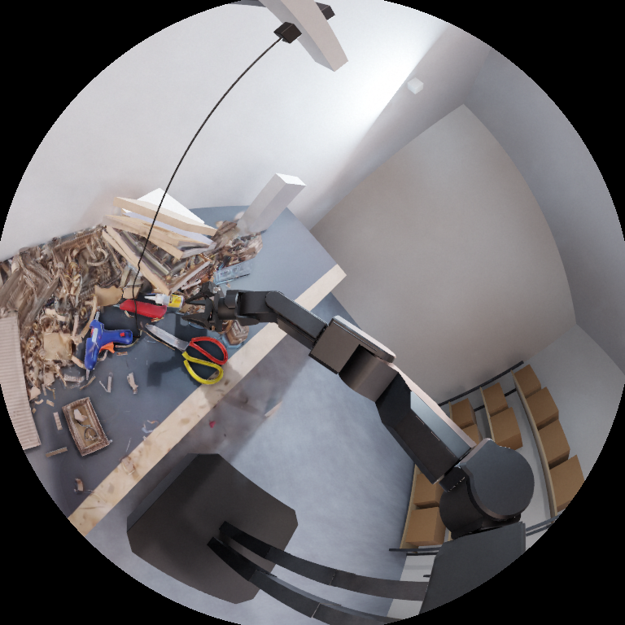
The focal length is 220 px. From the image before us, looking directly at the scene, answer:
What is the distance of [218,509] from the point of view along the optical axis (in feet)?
1.867

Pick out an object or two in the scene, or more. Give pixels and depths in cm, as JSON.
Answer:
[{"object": "white box", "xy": [270, 207], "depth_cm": 80.8}, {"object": "blue hot glue gun", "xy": [98, 334], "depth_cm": 29.9}]

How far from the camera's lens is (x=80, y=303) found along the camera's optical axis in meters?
0.295

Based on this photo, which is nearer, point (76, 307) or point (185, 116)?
point (76, 307)

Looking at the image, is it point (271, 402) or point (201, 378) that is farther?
point (271, 402)

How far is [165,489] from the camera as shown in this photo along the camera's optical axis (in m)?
0.497

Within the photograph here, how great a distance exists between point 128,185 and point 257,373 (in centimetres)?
126.8

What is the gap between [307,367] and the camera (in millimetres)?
1757

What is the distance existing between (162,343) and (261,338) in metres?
0.304

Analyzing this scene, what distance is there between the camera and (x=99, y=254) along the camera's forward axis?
370 millimetres

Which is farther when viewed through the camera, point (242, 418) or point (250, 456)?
point (242, 418)

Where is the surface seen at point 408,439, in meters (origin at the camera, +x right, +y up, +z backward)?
(0.153, -0.201, -0.288)

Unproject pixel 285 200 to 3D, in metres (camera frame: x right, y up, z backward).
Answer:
(-0.118, 0.484, -0.868)

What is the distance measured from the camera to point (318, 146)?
0.939 meters

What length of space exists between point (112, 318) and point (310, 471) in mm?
1423

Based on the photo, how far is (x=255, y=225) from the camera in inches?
34.25

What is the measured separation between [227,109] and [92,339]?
0.681 metres

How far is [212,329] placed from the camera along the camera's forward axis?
0.551m
